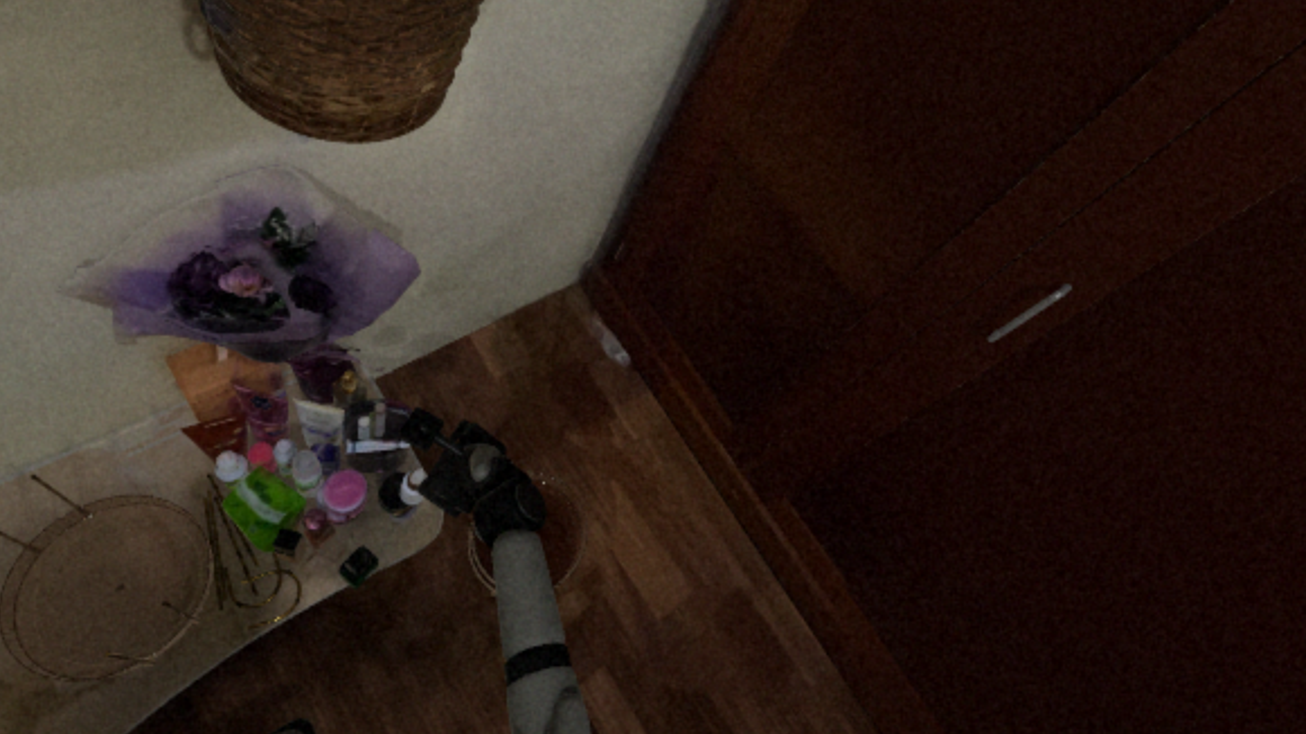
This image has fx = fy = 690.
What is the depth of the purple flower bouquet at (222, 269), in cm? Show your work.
Physical size ≈ 33.5 cm
Edge pixels: (151, 218), (353, 363)
Size in pixels = √((353 - 151)² + (363 - 218)²) = 249 px
Distance from the camera = focal length · physical size / size in pixels = 690 · 33.5 / 249 = 92.8 cm
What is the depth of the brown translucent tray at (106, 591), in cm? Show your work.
Physical size ≈ 23.9 cm
Edge pixels: (82, 506), (127, 670)
Size in pixels = √((127 - 82)² + (670 - 506)²) = 170 px
Distance from the camera = focal length · physical size / size in pixels = 690 · 23.9 / 170 = 97.0 cm
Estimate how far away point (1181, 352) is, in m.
0.832
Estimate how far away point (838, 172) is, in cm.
112.3
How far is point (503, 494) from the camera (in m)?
0.753
